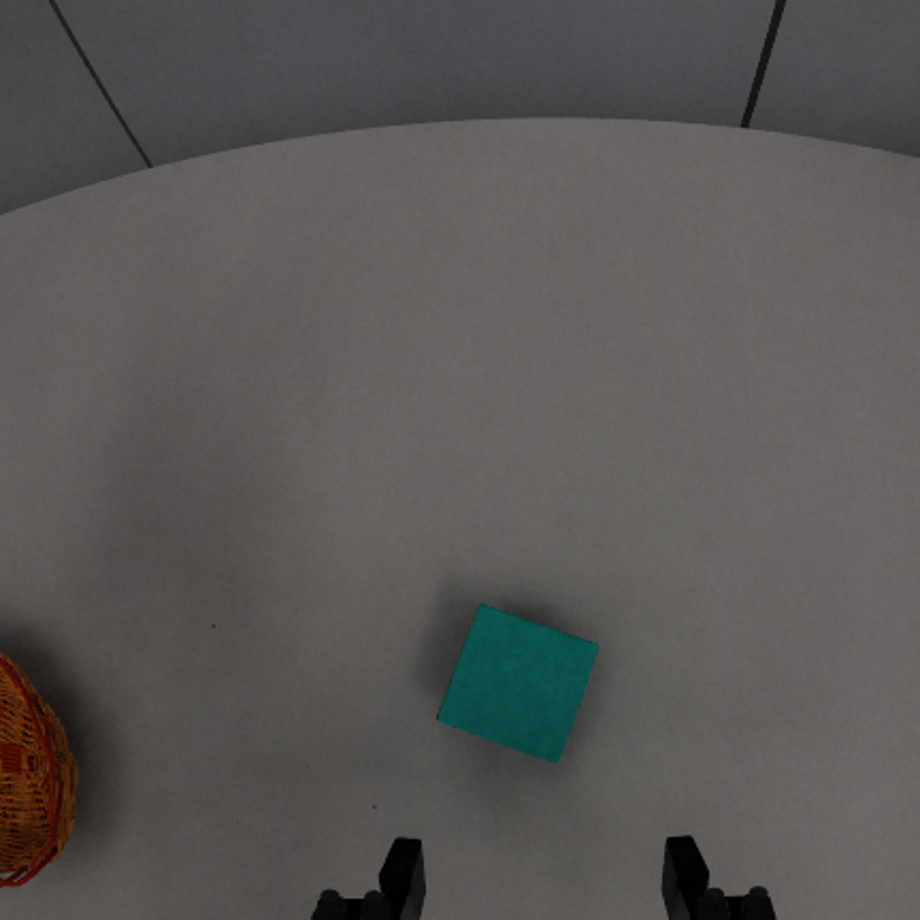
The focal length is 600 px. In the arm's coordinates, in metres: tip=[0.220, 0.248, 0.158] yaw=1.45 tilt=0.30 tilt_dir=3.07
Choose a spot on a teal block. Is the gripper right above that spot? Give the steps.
Teal block: at (535, 695)
Going straight down, the gripper lands at: (545, 815)
Gap right in the image ≈ -0.004 m
Gap up in the image ≈ 0.048 m
Image right, in the arm's axes = (cos(yaw), sin(yaw)) = (cos(1.45), sin(1.45)) = (0.121, 0.993)
Image up, in the arm's axes = (-sin(yaw), cos(yaw)) = (-0.993, 0.121)
Move = gap right × image right + gap up × image up = -0.004 × (0.121, 0.993) + 0.048 × (-0.993, 0.121) = (-0.048, 0.002) m
Goal = tip + move = (0.220, 0.248) + (-0.048, 0.002) = (0.172, 0.250) m
Distance to move = √((-0.048)² + 0.002²) = 0.048 m
Lined up (within 0.02 m)? 0.048 ≥ 0.02, so no
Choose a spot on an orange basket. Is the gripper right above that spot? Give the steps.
Orange basket: at (30, 780)
Going straight down, the gripper lands at: (545, 815)
Gap right in the image ≈ -0.242 m
Gap up in the image ≈ -0.025 m, ignoring height (the point only appears above the landing spot because of the viewpoint)
Image right, in the arm's axes = (cos(yaw), sin(yaw)) = (cos(1.45), sin(1.45)) = (0.121, 0.993)
Image up, in the arm's axes = (-sin(yaw), cos(yaw)) = (-0.993, 0.121)
Move = gap right × image right + gap up × image up = -0.242 × (0.121, 0.993) + (-0.025) × (-0.993, 0.121) = (-0.004, -0.243) m
Goal = tip + move = (0.220, 0.248) + (-0.004, -0.243) = (0.216, 0.005) m
Distance to move = √((-0.004)² + (-0.243)²) = 0.243 m
Lined up (within 0.02 m)? 0.243 ≥ 0.02, so no
